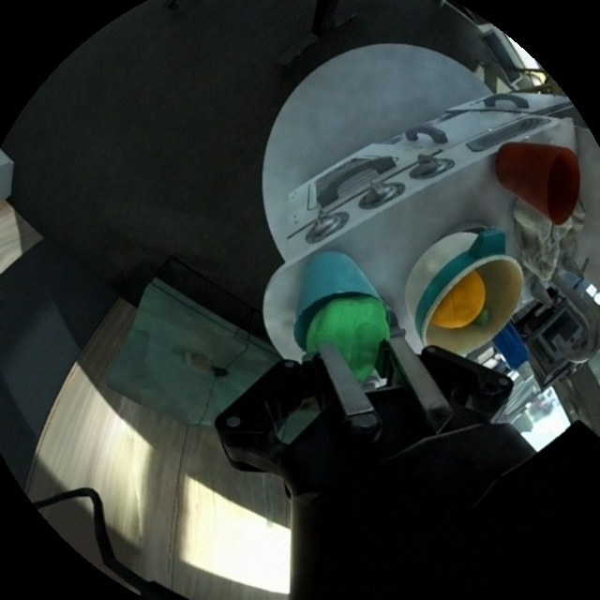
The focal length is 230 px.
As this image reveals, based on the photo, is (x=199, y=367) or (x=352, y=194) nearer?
(x=352, y=194)

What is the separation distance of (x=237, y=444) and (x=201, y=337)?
4.887 ft

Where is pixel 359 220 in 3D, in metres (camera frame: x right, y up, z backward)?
(0.058, 0.077, -0.211)

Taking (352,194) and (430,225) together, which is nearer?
(430,225)

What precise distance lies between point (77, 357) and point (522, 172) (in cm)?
214.0

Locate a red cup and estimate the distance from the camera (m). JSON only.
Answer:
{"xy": [531, 179], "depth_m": 0.107}

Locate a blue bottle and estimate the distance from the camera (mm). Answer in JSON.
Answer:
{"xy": [513, 352], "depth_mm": 224}

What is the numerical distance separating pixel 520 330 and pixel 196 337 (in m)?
2.214

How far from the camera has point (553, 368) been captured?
750 mm

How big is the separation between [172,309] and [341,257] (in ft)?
4.389

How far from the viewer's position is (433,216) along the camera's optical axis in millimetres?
200

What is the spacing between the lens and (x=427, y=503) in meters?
0.023

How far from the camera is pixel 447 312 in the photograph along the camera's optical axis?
0.163 meters

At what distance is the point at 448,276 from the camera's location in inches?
6.02

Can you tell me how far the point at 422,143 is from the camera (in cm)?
28.8

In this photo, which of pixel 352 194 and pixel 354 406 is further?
pixel 352 194

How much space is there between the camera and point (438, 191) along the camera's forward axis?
183mm

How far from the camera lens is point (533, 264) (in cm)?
20.2

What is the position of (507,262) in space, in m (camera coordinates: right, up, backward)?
(0.201, 0.036, -0.159)
